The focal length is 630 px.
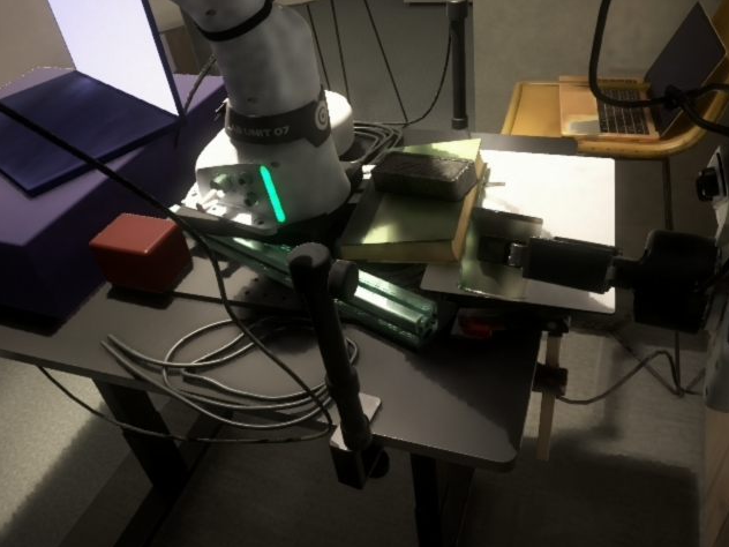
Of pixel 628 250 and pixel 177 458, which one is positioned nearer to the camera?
pixel 177 458

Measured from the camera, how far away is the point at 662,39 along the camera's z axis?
63.20 inches

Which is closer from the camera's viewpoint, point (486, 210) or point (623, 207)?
point (486, 210)

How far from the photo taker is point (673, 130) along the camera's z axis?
1.382m

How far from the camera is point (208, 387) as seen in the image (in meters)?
0.685

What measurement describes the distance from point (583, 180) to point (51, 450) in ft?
5.713

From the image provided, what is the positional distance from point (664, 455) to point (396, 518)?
70.3 cm

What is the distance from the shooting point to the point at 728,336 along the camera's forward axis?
40.8cm

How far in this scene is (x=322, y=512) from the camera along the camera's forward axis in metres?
1.602

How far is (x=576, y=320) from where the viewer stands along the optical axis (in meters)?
1.989

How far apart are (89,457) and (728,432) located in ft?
5.497

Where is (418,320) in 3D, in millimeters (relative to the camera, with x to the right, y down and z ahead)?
(56, 49, 654)

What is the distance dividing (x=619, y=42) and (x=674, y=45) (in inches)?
7.61

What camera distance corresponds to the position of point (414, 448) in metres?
0.605

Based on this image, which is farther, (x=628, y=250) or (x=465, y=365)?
(x=628, y=250)

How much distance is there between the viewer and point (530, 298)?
2.146 feet

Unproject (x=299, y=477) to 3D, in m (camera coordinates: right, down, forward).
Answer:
(-0.176, 0.549, 1.690)
